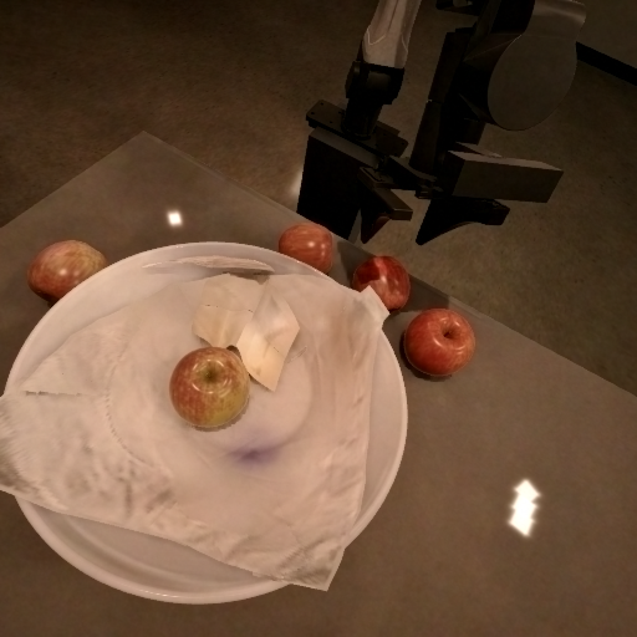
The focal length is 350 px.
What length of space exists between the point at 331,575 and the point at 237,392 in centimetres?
17.0

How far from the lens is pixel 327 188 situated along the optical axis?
73.8 centimetres

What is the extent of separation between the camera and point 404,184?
35.0 centimetres

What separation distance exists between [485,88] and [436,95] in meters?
0.082

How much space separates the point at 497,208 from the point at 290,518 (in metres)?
0.330

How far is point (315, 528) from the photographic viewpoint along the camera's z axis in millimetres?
257

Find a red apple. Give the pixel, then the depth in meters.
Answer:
(429,351), 0.412 meters

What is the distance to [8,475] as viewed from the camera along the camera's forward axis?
0.201 metres

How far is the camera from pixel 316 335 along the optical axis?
0.415 metres

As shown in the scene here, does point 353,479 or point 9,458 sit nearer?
point 9,458

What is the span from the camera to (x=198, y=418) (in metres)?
0.325

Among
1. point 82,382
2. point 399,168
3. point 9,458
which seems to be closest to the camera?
point 9,458

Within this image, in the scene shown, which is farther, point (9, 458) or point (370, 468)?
point (370, 468)

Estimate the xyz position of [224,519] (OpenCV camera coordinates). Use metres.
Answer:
(-0.073, 0.156, 0.272)

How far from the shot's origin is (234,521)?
0.271 metres

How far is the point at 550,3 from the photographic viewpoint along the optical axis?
20.5cm

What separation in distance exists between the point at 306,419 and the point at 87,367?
21.6 cm

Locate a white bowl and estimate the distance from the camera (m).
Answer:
[168, 570], 0.212 m

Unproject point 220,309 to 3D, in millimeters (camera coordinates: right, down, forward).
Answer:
(-110, -11, 395)
